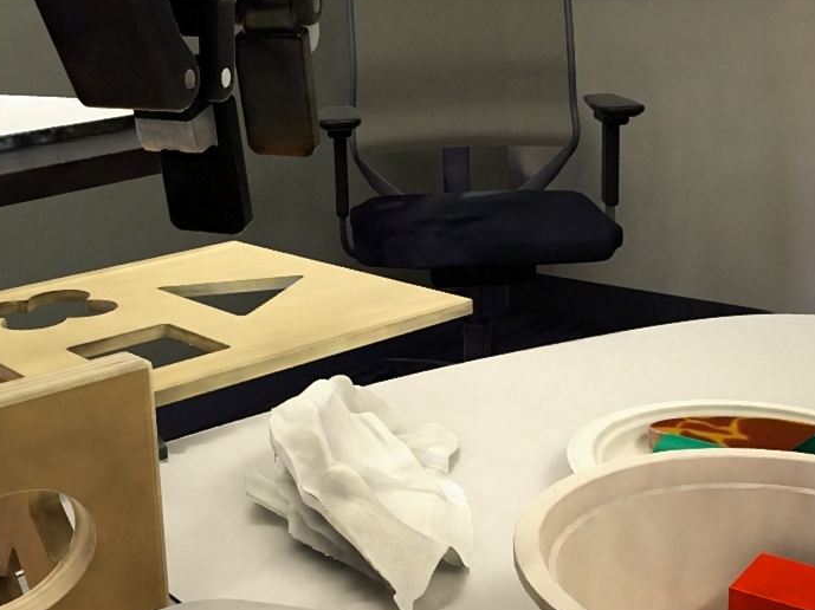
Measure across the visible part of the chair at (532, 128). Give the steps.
Physical span ≈ 58.5 cm
Opposite edges: (335, 166), (644, 108)
Span in the image = sqrt((644 - 335)^2 + (166 - 108)^2) = 314 px
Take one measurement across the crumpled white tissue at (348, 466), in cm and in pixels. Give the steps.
Physical span ≈ 9.9 cm
Opposite edges: (269, 413), (473, 552)
Span in the image = sqrt((473 - 269)^2 + (552 - 413)^2) = 247 px
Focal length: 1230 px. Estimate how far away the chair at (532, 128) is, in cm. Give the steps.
Distance = focal length * physical span / span in the image = 1230 * 58.5 / 314 = 229.2 cm
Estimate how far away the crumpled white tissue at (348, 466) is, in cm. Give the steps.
Distance = focal length * physical span / span in the image = 1230 * 9.9 / 247 = 49.3 cm
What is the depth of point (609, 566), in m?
0.408
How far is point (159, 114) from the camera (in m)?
0.298
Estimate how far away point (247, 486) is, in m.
0.540
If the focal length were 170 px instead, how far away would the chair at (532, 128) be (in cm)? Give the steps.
Distance = focal length * physical span / span in the image = 170 * 58.5 / 314 = 31.7 cm
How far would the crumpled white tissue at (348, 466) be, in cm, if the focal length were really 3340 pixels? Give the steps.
Distance = focal length * physical span / span in the image = 3340 * 9.9 / 247 = 133.9 cm
